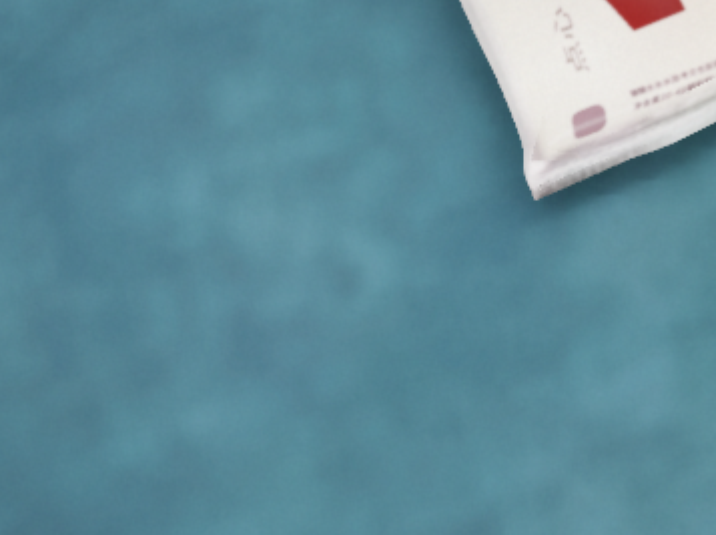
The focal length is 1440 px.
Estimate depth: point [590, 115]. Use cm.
32.8 cm

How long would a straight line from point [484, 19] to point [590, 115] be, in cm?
3.3 cm

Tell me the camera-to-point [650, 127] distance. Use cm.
33.5 cm

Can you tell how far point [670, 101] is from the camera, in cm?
32.9 cm

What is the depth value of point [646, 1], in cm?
32.6 cm

